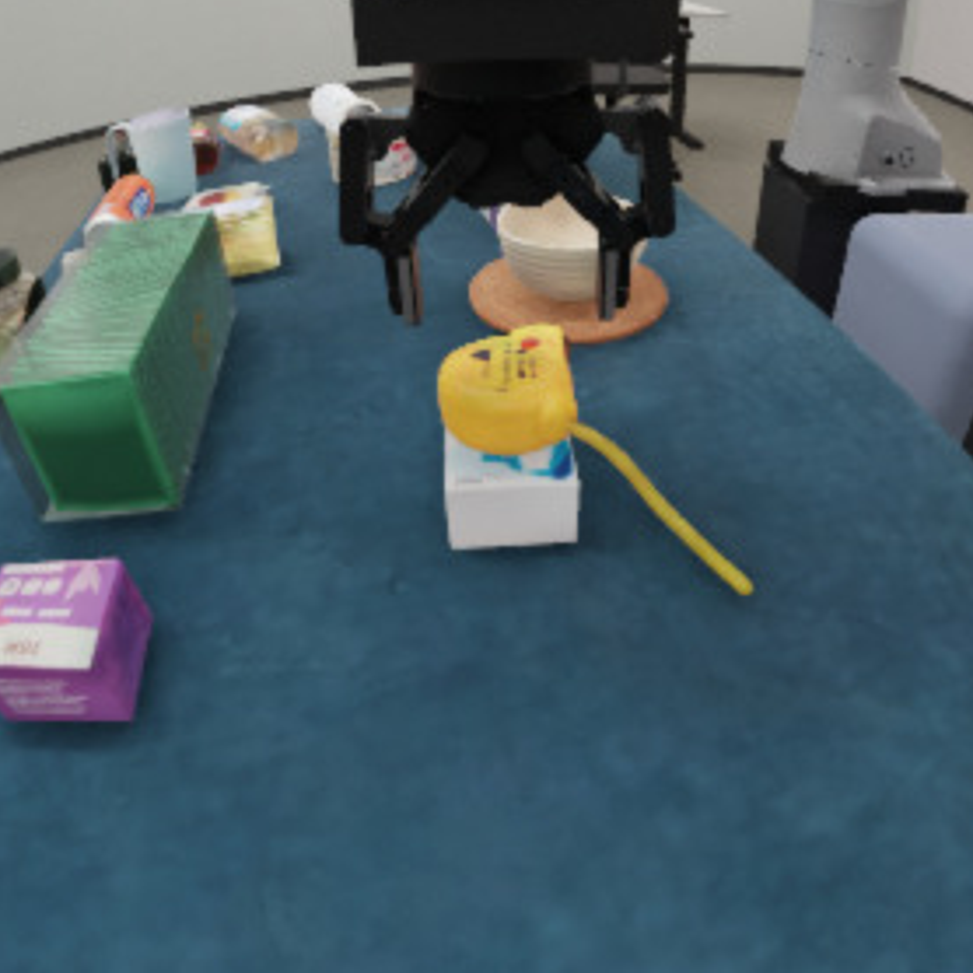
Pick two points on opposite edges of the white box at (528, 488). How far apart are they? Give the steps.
Actual size ≈ 6.2 cm
Edges: (444, 488), (576, 488)
Size in pixels = 576 − 444 = 132 px
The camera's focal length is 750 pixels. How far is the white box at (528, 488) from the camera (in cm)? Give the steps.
Depth = focal length × actual size ÷ size in pixels = 750 × 6.2 ÷ 132 = 35.2 cm
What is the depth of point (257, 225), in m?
0.603
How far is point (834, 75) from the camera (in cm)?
71.3
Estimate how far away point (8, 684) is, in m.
0.261
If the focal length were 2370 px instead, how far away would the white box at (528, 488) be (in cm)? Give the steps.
Depth = focal length × actual size ÷ size in pixels = 2370 × 6.2 ÷ 132 = 111.3 cm
